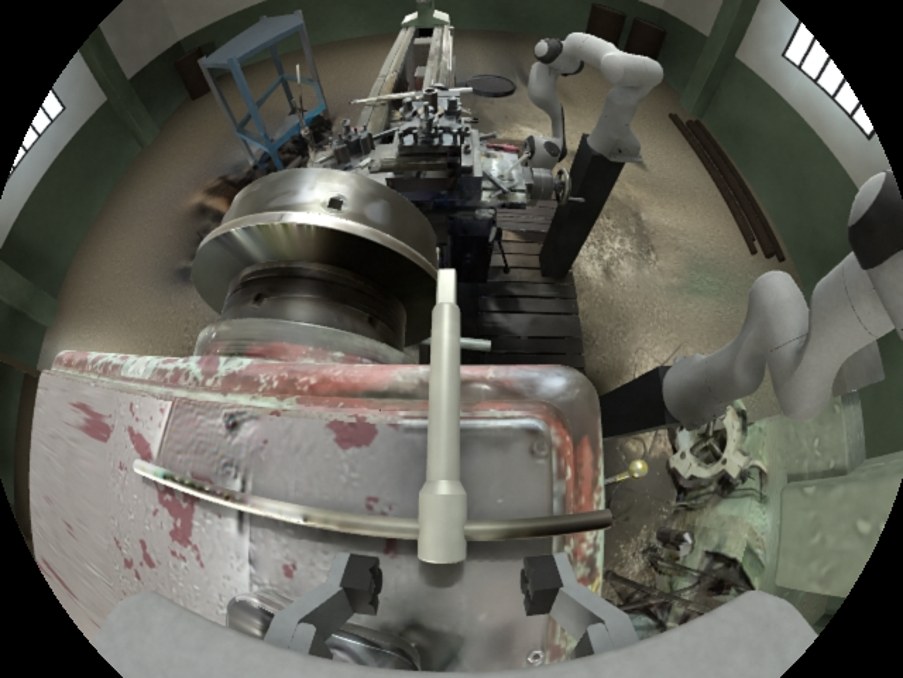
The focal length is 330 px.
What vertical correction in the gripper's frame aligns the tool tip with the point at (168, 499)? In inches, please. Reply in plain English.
The TCP, moving up or down in the end effector's frame to center on the point at (168, 499), needs to go 2.0 inches down.
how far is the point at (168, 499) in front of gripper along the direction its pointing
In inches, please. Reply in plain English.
In the pointing direction, the distance still to close between the jaws and the point at (168, 499) is 2.0 inches.
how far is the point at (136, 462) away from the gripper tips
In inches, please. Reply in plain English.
The separation between the fingertips and the point at (136, 462) measures 9.9 inches.
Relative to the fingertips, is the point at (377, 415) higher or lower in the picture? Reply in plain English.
In the picture, the point at (377, 415) appears higher than the fingertips.
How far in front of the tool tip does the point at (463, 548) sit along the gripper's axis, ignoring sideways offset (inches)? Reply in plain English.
For the fingertips to be even with the point at (463, 548), the arm must advance 1.4 inches.
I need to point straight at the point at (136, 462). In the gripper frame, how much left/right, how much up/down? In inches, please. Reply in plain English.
The in-plane displacement from the gripper axis to the point at (136, 462) amounts to 9.6 inches left and 1.0 inches down.
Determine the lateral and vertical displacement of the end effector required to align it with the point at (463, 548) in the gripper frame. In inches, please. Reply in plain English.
To center the point at (463, 548) on the tool axis, the gripper moves 0.2 inches right and 1.2 inches down.
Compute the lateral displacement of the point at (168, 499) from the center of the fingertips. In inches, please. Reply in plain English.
Centering the tool tip on the point at (168, 499) calls for a sideways translation of 8.3 inches left.
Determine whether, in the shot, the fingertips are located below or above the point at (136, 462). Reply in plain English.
The fingertips appear below the point at (136, 462) in the shot.
